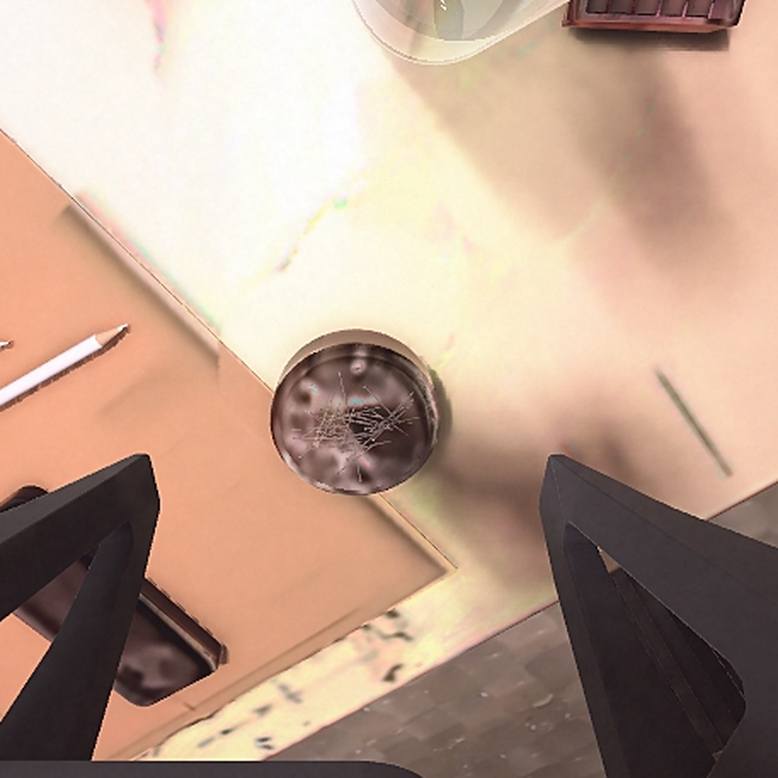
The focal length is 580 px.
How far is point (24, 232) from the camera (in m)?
0.266
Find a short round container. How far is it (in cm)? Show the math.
Location: (343, 387)
Edges: (270, 411), (440, 411)
Span in the image = 440 - 270 = 170 px
Real span ≈ 8.2 cm
Distance = focal length · real span / span in the image = 580 · 8.2 / 170 = 28.0 cm
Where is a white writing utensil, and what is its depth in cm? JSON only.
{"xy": [80, 348], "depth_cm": 28.3}
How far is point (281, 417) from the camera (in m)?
0.277
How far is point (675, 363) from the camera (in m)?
0.295
